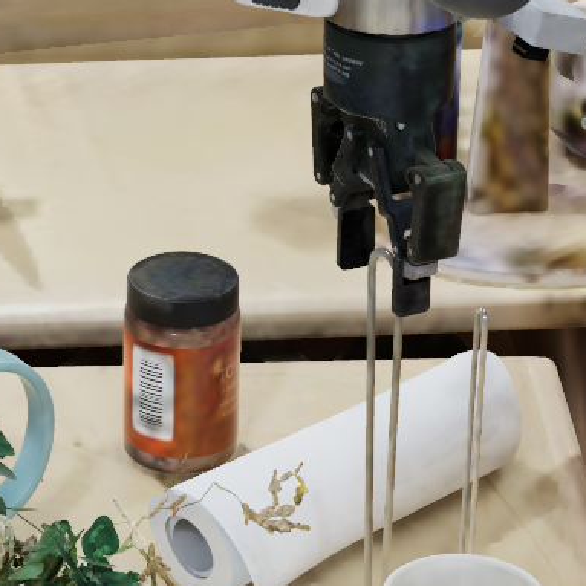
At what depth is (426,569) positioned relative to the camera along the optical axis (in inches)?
104.54

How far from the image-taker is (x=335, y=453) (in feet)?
9.79

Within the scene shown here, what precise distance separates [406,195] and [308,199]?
0.318 feet

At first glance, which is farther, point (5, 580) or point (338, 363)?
point (338, 363)

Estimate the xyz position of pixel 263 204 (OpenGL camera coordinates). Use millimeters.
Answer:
(-26, 78, -4199)

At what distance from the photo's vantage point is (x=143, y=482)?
308.3 centimetres

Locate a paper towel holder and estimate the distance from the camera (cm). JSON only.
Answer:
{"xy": [371, 323], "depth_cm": 278.9}

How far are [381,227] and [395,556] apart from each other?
1141mm

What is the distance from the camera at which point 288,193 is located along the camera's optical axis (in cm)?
421.8

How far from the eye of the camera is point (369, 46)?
266.3 cm

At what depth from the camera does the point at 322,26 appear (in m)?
4.52

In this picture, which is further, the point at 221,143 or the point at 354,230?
the point at 221,143

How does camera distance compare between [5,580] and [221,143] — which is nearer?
[5,580]

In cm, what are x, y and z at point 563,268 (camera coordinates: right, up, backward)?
(23.0, 2.1, -406.3)

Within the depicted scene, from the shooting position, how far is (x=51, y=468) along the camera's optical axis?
10.159ft

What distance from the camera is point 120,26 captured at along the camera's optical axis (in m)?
4.50

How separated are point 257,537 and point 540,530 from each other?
0.712 ft

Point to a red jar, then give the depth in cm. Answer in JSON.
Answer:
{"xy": [158, 430], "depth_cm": 307.6}

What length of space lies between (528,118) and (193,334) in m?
1.12
